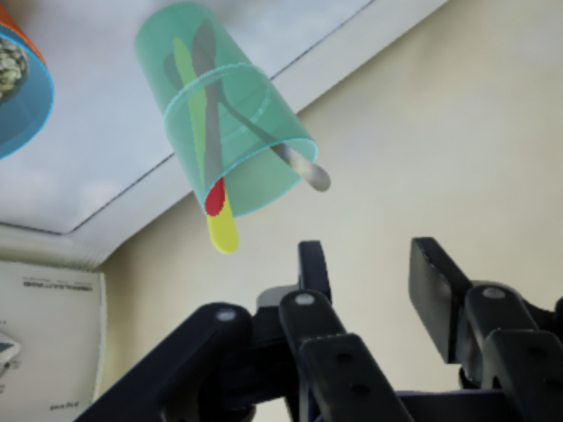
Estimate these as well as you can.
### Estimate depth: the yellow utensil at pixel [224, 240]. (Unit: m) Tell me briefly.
Maybe 0.331 m.

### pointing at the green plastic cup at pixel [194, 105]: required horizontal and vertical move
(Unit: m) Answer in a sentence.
Move the gripper 0.076 m to the left and 0.028 m up.

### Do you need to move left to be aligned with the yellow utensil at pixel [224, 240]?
Yes.

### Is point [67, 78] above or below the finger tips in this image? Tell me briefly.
In the image, point [67, 78] is above the finger tips.

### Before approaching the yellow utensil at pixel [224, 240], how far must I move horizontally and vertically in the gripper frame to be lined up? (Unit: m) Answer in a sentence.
Aligning the claw with the yellow utensil at pixel [224, 240] in gripper coordinates takes 0.057 m to the left and 0.053 m down.

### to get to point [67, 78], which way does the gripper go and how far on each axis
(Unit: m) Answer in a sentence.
Go 0.173 m to the left, 0.039 m up and 0.233 m forward.

